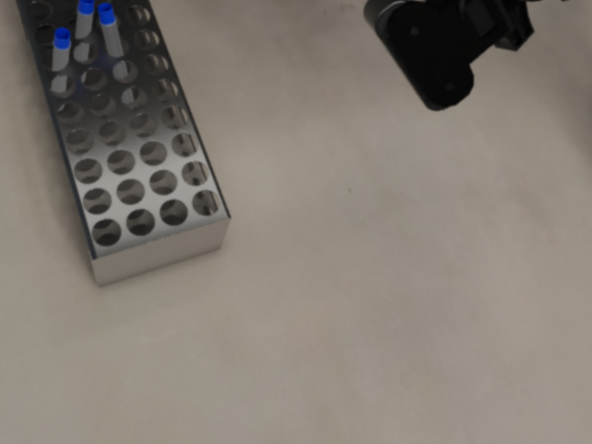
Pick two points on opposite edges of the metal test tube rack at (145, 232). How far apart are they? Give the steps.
Real span ~ 10.9 cm
Opposite edges: (54, 131), (182, 90)
Apparent span = sqrt((182 - 54)**2 + (131 - 90)**2) = 134 px
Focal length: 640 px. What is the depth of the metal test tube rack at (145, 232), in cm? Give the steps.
Distance from the camera = focal length * real span / apparent span = 640 * 10.9 / 134 = 52.1 cm
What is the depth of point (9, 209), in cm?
56.5
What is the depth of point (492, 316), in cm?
58.7
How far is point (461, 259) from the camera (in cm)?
60.6
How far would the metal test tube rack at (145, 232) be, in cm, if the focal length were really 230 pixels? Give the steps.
Distance from the camera = focal length * real span / apparent span = 230 * 10.9 / 134 = 18.7 cm
